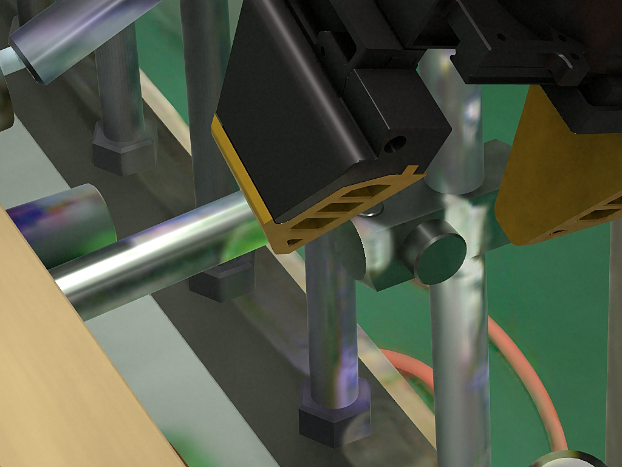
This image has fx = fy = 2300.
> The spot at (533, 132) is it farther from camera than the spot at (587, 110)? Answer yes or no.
Yes.
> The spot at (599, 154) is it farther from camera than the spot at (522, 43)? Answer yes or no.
Yes.
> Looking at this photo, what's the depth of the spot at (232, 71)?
577 mm.
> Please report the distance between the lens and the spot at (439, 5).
540 mm.
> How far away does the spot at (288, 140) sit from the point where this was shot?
559 mm.
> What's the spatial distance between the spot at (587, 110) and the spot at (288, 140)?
73 mm.
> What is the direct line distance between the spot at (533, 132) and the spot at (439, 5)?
114 mm.
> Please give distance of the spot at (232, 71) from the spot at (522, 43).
79 mm.
